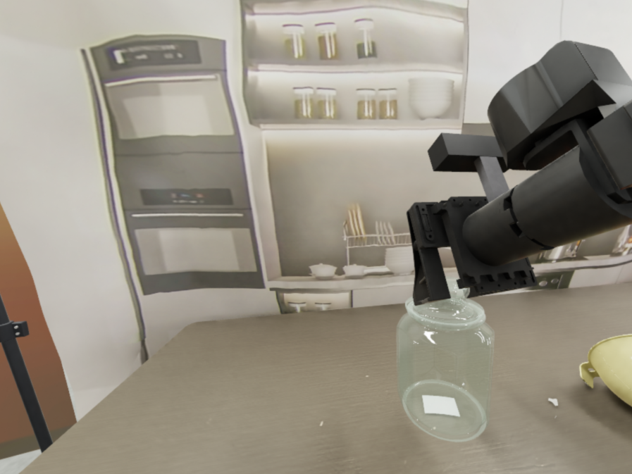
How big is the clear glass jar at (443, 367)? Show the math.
Physical size ≈ 13.6 cm
Edges: (439, 438), (446, 324)
Apparent size = sqrt((446 - 439)^2 + (438 - 324)^2) = 114 px
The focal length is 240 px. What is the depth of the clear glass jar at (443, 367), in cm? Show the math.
Distance from the camera = focal length * physical size / apparent size = 240 * 13.6 / 114 = 28.6 cm
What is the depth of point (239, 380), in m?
0.398
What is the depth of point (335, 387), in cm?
37.5
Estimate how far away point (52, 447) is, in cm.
28.9
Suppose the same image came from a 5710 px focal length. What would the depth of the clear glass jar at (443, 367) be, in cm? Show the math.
Distance from the camera = focal length * physical size / apparent size = 5710 * 13.6 / 114 = 681.2 cm
